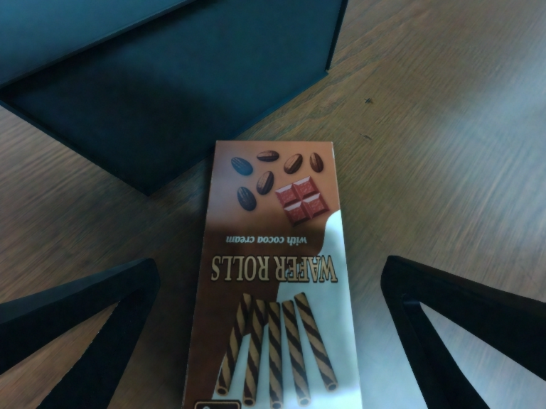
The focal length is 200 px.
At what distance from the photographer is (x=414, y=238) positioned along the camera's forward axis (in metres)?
0.127

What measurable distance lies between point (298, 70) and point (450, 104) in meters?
0.133

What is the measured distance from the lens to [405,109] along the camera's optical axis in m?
0.164

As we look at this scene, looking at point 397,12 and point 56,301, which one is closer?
point 56,301

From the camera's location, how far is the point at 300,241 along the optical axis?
10.2 centimetres

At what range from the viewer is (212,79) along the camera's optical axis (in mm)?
108

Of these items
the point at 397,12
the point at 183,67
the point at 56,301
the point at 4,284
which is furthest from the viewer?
the point at 397,12

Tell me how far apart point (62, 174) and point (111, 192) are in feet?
0.135

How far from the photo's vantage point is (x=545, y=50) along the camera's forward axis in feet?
0.625

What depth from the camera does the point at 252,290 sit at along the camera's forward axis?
94mm

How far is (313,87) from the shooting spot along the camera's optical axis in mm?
171

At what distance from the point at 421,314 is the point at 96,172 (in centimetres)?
20.1

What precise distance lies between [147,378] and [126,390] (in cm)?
1.1

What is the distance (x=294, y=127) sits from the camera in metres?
0.156

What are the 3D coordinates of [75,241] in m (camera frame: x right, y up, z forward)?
(-0.126, -0.023, 0.125)

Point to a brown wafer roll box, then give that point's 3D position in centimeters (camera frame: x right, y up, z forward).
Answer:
[287, 340], at (0.7, -6.1, 8.7)

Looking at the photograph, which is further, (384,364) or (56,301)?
(384,364)

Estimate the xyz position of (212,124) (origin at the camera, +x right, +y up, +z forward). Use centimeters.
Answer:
(-4.0, 5.4, 13.2)
